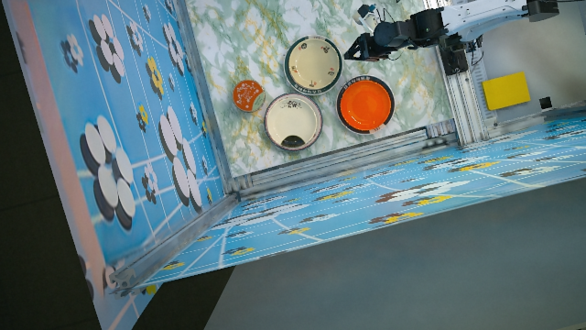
Q: Determine whether the cream plate near (285, 127) is positioned farther from the camera than the point at (38, 202). (Y/N)
A: N
Q: Does the point at (202, 309) fall at a range of less than 5 m from the camera? (Y/N)
A: Y
Q: If I drew a straight line from the yellow block near (515, 85) to the orange plate near (357, 112), how long would it be? No need to be exact.
A: Just about 0.5 m.
